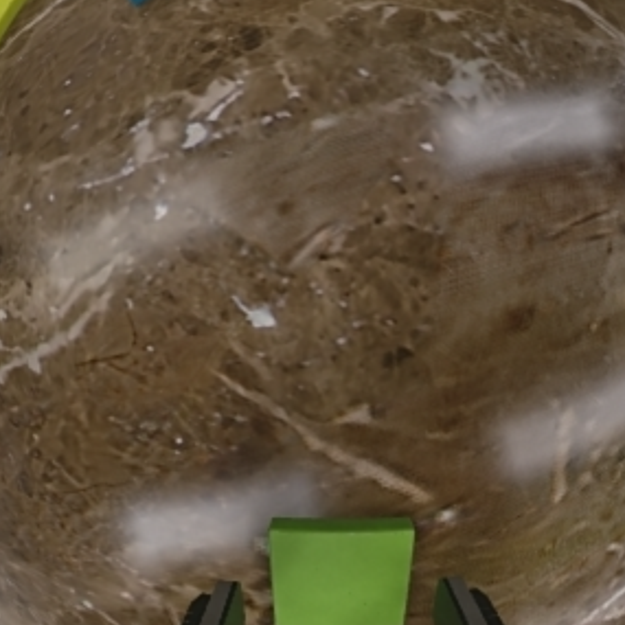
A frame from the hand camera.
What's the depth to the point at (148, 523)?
122 mm
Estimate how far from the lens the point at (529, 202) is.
117 mm
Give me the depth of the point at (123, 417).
122 mm
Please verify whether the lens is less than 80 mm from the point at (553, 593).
no
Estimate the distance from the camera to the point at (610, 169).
115 mm
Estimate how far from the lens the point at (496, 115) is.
117 mm
